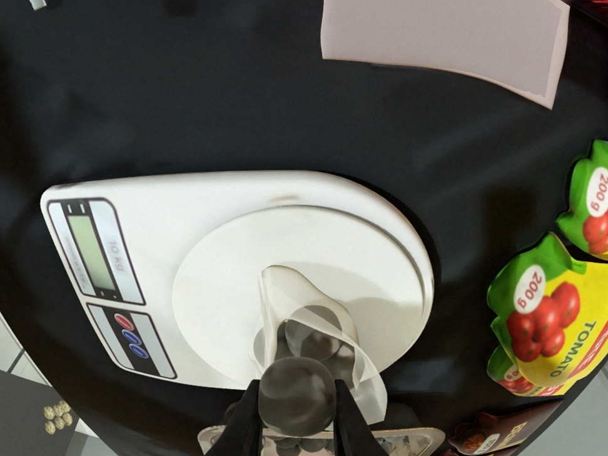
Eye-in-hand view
Operator: right shift needed to reach the dark brown pouch @ (x=506, y=431)?
A. Yes
B. No
Robot: A. Yes
Operator: Am I to the right of the sauce pouch @ (x=536, y=321), meaning I should slide left?
A. Yes
B. No
Robot: B. No
Operator: What distance lies between the translucent plastic bag @ (x=308, y=307) and the tips of the gripper?
A. 3.4 centimeters
B. 2.0 centimeters
C. 0.7 centimeters
D. 1.2 centimeters
Robot: A. 3.4 centimeters
Operator: How far does the hand have to reach forward to get level with the sauce pouch @ (x=536, y=321)?
A. 7.2 centimeters
B. 3.7 centimeters
Robot: B. 3.7 centimeters
Operator: How far is it, along the gripper's heading, from the fingertips to the dark brown pouch @ (x=506, y=431)?
A. 5.2 centimeters
B. 3.0 centimeters
Robot: A. 5.2 centimeters
